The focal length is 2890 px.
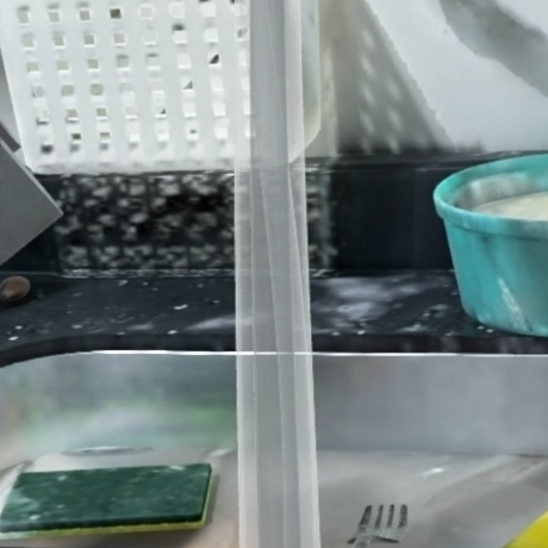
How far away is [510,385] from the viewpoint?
146.2 cm

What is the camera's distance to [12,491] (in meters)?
1.472

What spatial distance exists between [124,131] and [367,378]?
18.8cm

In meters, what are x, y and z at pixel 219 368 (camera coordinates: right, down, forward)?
(-0.028, 0.049, 1.509)

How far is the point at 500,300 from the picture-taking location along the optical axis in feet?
4.762

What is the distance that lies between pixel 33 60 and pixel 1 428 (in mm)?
195

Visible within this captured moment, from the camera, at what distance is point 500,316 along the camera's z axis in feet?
4.777

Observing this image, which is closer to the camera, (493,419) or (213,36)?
(493,419)

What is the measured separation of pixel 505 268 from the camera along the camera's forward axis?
1.440 metres

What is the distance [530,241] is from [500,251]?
0.064 feet

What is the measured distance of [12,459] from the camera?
152.9 cm

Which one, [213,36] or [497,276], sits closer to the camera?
[497,276]

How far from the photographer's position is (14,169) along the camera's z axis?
3.862 ft

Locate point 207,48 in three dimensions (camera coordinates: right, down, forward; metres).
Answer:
(-0.034, -0.117, 1.501)

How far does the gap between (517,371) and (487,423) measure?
0.108 ft

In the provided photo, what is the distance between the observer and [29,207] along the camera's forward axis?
119.1 cm

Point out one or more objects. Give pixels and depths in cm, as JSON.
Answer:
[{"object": "white basket", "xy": [74, 78], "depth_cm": 153.1}, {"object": "green sponge", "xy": [58, 497], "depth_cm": 145.8}]
